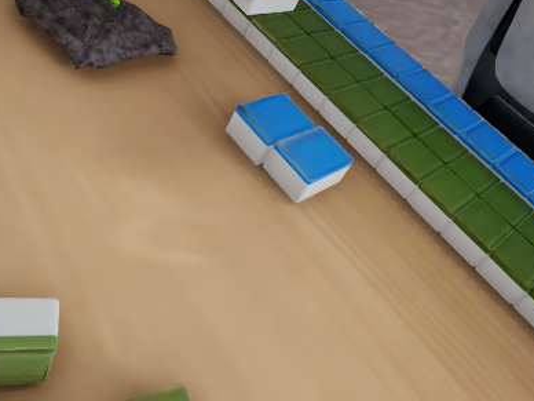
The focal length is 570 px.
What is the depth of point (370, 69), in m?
0.44
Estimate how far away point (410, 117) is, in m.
0.41
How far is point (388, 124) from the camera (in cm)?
39.3
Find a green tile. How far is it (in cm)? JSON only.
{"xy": [443, 204], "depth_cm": 35.3}
